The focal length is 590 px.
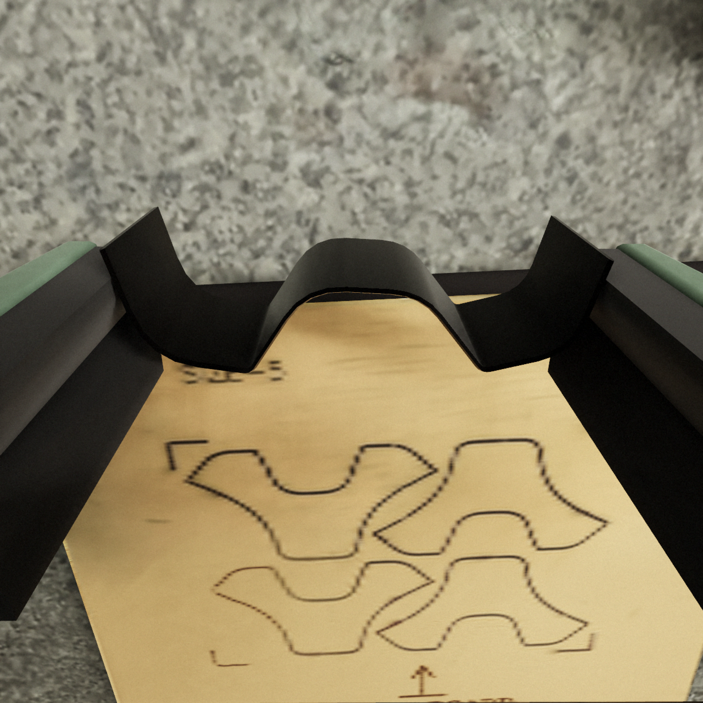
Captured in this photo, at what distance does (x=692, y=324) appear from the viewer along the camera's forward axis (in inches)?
2.53

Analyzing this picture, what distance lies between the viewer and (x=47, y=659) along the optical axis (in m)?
0.221

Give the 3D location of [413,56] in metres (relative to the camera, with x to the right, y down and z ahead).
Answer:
(0.014, -0.068, 0.136)

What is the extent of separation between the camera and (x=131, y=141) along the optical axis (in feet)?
0.467

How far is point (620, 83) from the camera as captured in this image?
0.457ft

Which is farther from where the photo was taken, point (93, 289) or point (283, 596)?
point (283, 596)

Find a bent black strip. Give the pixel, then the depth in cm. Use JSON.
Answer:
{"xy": [578, 271], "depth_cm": 8.4}

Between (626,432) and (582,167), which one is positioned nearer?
(626,432)

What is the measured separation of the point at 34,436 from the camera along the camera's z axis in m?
0.065

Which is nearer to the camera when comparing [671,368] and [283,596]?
[671,368]

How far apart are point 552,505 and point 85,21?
0.560 feet

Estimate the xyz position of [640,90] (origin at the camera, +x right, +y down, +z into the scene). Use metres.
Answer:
(0.068, -0.062, 0.140)

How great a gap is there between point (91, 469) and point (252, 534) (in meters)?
0.110

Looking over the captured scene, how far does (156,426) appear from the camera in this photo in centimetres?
15.6

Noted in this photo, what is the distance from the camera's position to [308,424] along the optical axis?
157 millimetres

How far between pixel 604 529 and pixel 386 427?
2.97 inches

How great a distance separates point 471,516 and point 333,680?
0.082 m

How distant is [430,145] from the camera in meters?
0.144
